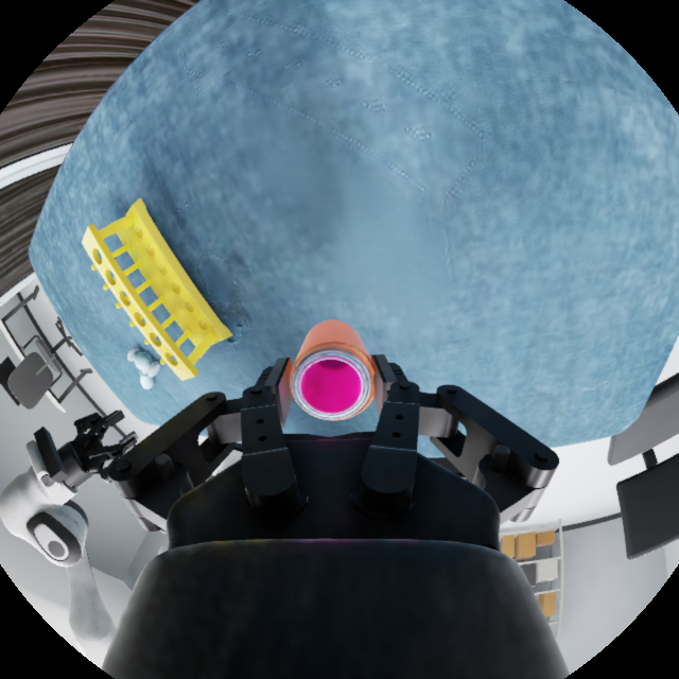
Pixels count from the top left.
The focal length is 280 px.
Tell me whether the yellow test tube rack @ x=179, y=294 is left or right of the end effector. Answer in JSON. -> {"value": "left"}
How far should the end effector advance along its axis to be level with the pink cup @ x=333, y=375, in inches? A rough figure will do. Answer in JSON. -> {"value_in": 1}
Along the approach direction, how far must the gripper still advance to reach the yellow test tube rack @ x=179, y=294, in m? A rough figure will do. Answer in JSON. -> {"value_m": 0.20}
